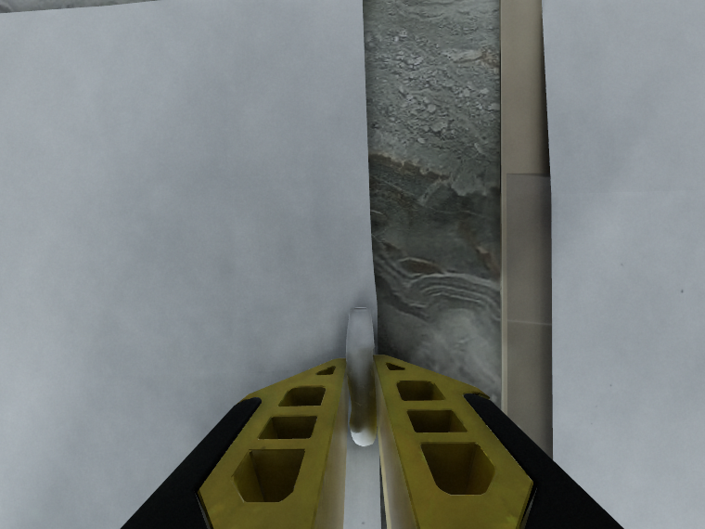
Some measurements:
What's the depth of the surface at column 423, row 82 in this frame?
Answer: Close to 9.8 cm.
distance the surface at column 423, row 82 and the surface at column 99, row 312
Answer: Roughly 15.6 cm in a straight line.
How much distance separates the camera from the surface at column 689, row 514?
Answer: Roughly 8.5 cm from the viewpoint.
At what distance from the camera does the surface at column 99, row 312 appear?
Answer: 9.8 cm.
